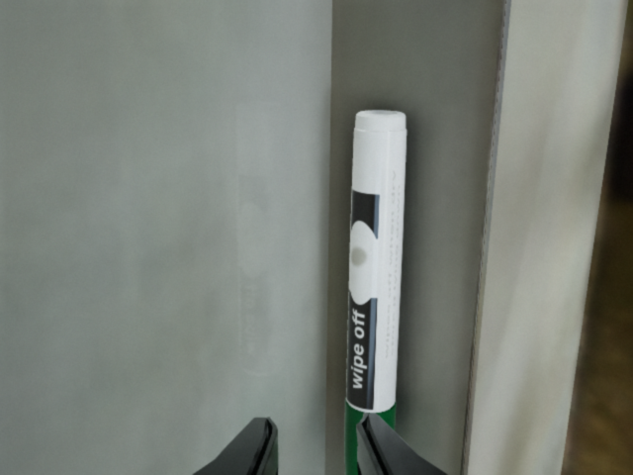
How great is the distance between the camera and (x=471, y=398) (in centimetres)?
21.7

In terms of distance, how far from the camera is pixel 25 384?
135 mm

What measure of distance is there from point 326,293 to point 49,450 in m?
0.12

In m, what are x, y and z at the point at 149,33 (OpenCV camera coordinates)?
(-0.038, -0.046, 0.148)

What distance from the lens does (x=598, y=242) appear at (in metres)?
0.96

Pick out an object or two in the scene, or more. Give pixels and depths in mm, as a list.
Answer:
- green marker (367, 270): 209 mm

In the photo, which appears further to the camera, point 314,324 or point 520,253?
point 520,253

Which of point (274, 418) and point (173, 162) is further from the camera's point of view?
point (274, 418)

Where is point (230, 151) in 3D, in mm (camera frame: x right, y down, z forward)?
(-23, -23, 179)

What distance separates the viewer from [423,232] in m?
0.21

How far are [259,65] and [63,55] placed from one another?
2.56 inches

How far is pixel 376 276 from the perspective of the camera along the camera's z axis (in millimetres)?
208

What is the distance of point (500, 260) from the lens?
52.1cm

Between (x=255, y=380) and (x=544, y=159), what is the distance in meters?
0.46

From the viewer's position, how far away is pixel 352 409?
0.23m

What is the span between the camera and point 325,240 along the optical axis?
233mm

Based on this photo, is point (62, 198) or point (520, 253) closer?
point (62, 198)

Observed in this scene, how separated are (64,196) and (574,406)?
105.4cm
